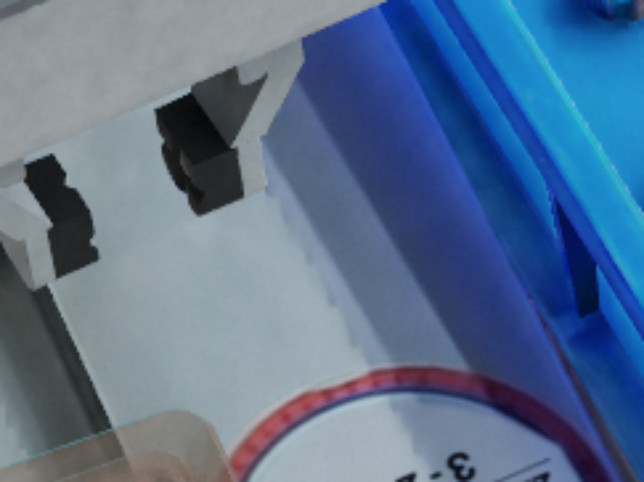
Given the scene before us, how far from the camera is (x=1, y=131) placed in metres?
1.03

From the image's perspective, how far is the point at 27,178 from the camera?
3.524 ft

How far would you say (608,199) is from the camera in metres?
1.29

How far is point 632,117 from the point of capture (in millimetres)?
1395

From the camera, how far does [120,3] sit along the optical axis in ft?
3.34

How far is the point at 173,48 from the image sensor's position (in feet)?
3.39

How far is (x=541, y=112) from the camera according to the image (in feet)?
4.28

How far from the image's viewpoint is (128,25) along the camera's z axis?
1024 mm
